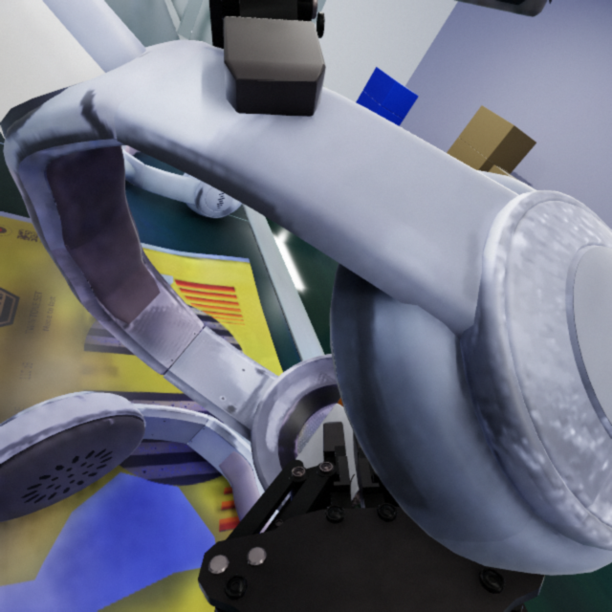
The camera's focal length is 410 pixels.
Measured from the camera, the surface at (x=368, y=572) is 10.6 cm away.
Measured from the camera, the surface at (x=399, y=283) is 6.8 cm away.
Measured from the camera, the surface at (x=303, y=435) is 20.8 cm away.
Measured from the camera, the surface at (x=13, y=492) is 20.7 cm away.
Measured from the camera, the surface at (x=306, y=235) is 7.1 cm away.
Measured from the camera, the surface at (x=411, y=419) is 6.9 cm away.
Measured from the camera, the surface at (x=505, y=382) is 6.2 cm away.
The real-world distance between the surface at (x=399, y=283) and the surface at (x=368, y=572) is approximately 8.2 cm.
